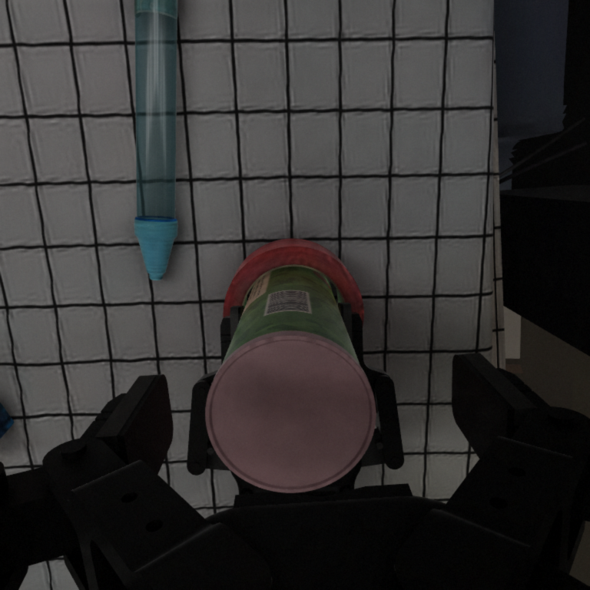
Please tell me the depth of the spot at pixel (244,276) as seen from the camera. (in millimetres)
It's roughly 339 millimeters from the lens.
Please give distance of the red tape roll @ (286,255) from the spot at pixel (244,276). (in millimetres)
I'd say 33 millimeters.
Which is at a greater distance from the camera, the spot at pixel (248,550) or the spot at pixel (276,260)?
the spot at pixel (276,260)
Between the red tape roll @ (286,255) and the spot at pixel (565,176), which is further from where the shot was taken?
The more distant is the spot at pixel (565,176).
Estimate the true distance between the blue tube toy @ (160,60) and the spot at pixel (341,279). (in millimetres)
It's about 189 millimeters.
